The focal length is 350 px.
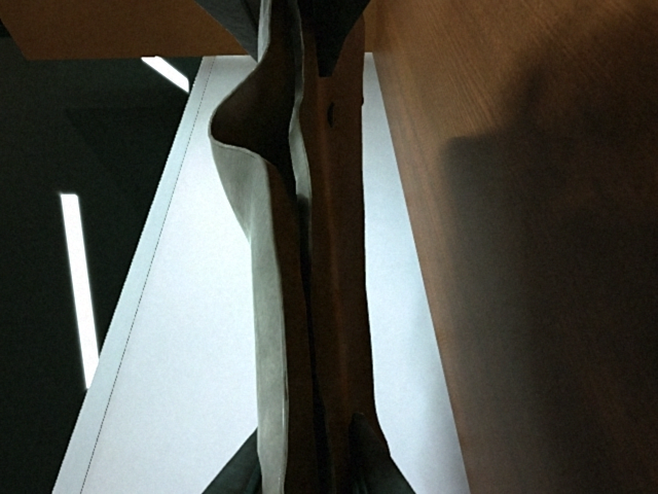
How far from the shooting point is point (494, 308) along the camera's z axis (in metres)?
0.267

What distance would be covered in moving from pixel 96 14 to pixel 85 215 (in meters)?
0.453

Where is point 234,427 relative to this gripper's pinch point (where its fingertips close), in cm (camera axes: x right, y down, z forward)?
(-9.2, 13.6, 26.9)

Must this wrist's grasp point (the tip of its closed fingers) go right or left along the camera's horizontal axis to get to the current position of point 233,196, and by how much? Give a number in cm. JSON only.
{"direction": "left", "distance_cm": 1.8}

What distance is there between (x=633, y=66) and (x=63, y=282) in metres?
0.662

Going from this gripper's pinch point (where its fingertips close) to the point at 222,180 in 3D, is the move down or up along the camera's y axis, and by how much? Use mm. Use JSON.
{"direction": "up", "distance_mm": 64}

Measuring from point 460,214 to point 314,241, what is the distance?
0.945 ft

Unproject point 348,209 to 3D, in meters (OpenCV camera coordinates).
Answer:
(0.015, -0.030, 0.280)

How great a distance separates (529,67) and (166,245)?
1.513 feet

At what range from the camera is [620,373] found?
0.154 m

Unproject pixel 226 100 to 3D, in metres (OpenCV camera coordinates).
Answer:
(-0.024, -0.034, 0.080)

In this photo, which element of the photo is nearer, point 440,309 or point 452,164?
point 452,164

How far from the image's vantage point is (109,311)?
0.498 m

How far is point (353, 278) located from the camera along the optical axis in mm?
283

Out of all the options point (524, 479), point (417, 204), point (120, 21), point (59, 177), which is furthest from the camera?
point (120, 21)

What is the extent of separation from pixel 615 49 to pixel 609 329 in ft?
0.405

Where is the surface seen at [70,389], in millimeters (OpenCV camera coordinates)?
(-323, 178, 437)

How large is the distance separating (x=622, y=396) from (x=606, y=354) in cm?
1.8

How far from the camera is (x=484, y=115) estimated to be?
0.893ft

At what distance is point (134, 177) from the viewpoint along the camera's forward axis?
0.658m

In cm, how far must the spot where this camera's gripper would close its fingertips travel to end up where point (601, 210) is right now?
16.3

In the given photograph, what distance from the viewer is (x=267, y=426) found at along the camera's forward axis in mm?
61

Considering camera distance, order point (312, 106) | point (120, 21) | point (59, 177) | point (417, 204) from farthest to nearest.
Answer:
point (120, 21)
point (59, 177)
point (417, 204)
point (312, 106)

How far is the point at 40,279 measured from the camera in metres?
0.530

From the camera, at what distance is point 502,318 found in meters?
0.256

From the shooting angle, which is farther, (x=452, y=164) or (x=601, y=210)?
(x=452, y=164)

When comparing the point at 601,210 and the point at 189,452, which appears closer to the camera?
the point at 601,210
